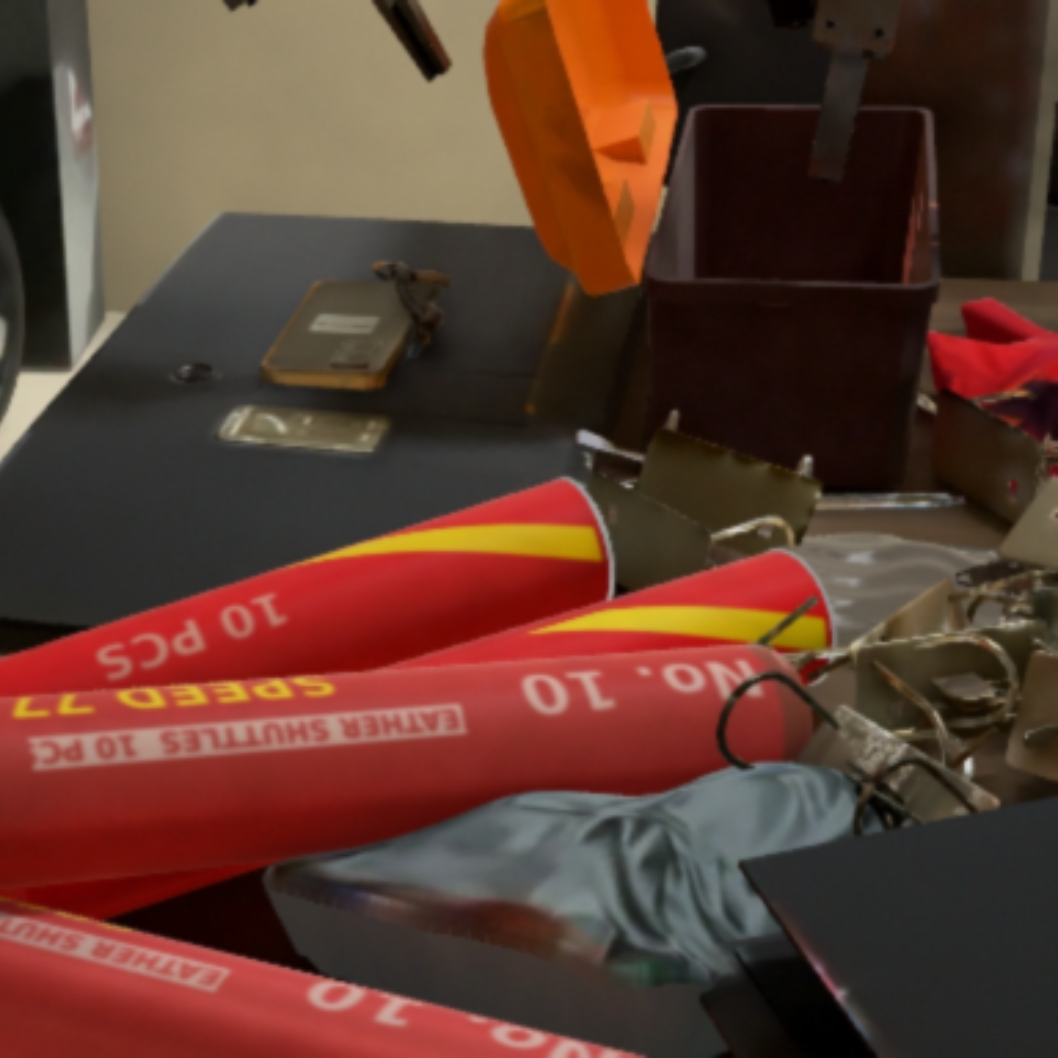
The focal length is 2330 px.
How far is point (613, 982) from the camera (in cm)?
85.3
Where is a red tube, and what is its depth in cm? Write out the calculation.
Pixel: (208, 805)
Edges: (347, 672), (365, 845)
Span in pixels = √((365 − 347)² + (845 − 672)²) = 174 px
Real span ≈ 7.2 cm
Distance = focal length × real span / span in pixels = 2330 × 7.2 / 174 = 96.4 cm
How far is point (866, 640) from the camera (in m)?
1.09
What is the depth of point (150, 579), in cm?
122.6
